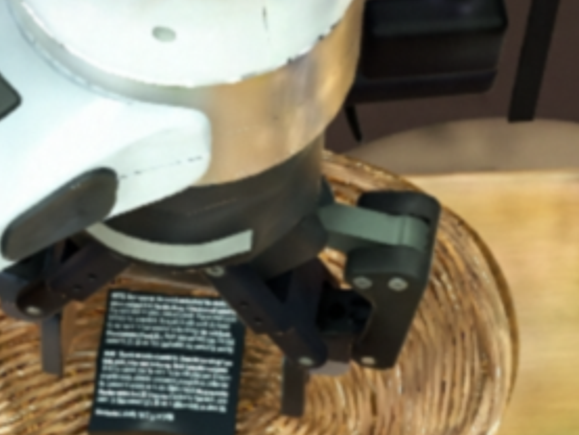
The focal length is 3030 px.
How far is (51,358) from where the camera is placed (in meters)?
0.896

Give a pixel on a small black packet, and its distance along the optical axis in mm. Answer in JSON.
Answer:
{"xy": [139, 383], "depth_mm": 908}

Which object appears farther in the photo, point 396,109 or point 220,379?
point 396,109

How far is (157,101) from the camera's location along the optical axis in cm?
70.3

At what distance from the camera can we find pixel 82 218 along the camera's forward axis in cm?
72.1

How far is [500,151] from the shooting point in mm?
1376

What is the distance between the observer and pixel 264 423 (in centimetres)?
92.0

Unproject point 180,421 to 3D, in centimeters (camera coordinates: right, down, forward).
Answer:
(-3.2, 6.1, 90.3)

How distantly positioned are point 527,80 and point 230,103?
2.077 feet

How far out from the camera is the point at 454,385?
0.889 m

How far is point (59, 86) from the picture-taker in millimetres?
709

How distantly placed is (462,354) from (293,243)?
0.096m

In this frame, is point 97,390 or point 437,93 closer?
point 97,390

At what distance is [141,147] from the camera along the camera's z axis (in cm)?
70.7

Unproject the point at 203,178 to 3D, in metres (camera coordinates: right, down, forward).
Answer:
(-0.021, -0.009, 0.733)

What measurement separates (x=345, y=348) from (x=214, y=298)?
0.071m

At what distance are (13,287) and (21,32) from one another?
167 mm

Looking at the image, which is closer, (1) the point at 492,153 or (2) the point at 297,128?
(2) the point at 297,128
